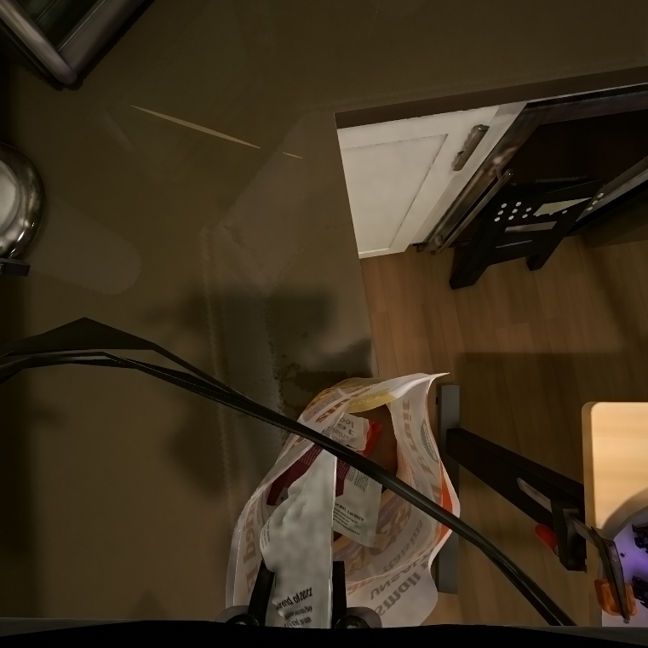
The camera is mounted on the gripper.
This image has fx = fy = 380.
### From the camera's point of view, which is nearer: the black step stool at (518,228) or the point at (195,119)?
The point at (195,119).

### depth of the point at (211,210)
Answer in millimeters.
Roughly 525 mm.

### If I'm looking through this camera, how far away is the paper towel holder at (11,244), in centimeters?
Roughly 50.4 cm.

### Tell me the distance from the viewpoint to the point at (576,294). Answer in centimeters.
Roughly 143.0 cm.

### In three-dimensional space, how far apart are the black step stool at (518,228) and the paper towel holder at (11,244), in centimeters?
Roughly 118.6 cm.

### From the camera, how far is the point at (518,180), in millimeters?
Roughly 944 mm.

